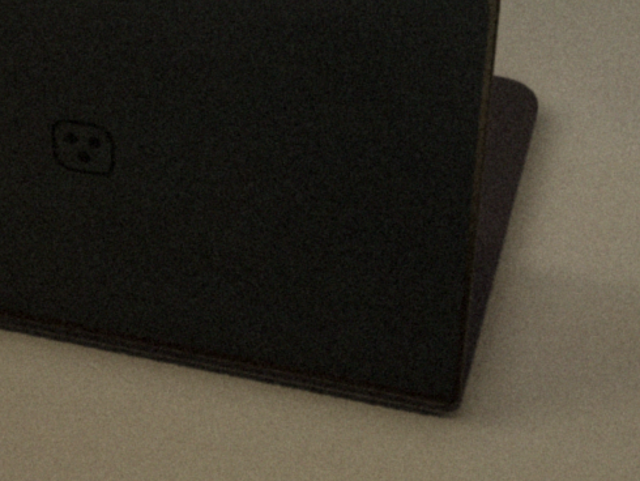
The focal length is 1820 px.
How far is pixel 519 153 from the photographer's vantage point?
968 mm

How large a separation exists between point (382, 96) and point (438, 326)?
0.409 ft

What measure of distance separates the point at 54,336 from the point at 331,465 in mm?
157

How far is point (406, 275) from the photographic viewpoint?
791 millimetres

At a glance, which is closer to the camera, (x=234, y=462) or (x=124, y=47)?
(x=124, y=47)

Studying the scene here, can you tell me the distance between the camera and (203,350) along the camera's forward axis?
855 mm

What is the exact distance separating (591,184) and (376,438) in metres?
0.214

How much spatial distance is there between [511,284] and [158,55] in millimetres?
257

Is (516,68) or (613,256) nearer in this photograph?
(613,256)

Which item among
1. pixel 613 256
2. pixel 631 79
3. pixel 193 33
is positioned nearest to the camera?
pixel 193 33

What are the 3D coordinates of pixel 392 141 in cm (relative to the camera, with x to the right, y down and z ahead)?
(3.0, -4.0, 74.5)

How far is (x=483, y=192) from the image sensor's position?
0.945 meters

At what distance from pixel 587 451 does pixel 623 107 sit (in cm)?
25.4

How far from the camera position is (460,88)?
0.719 m

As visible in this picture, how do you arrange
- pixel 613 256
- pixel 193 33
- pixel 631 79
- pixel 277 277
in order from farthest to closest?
pixel 631 79
pixel 613 256
pixel 277 277
pixel 193 33

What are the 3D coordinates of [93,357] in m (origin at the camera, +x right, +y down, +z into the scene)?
(-0.110, 0.057, 0.879)

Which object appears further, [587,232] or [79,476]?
[587,232]

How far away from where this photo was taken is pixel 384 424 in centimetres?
85.1

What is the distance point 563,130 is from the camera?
100.8 centimetres

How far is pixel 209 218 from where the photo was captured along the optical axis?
799mm

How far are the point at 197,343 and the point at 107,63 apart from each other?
0.521ft

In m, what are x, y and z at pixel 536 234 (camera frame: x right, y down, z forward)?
(0.112, -0.003, 0.946)

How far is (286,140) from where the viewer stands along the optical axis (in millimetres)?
759
